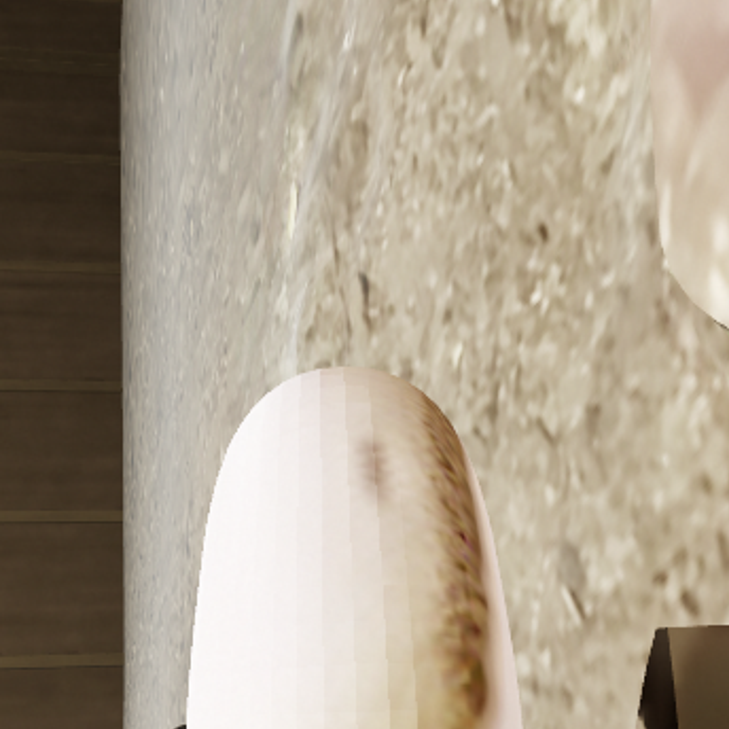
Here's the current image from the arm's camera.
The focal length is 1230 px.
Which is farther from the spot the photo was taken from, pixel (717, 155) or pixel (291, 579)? My answer is pixel (717, 155).
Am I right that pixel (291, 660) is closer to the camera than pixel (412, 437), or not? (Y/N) Y
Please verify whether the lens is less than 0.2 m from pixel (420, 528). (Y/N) Y
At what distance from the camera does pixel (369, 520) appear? I'd say 0.091 m.
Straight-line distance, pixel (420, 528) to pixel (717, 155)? Roughly 0.233 m in a straight line.
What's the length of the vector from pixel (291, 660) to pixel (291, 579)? Looks like 0.007 m.
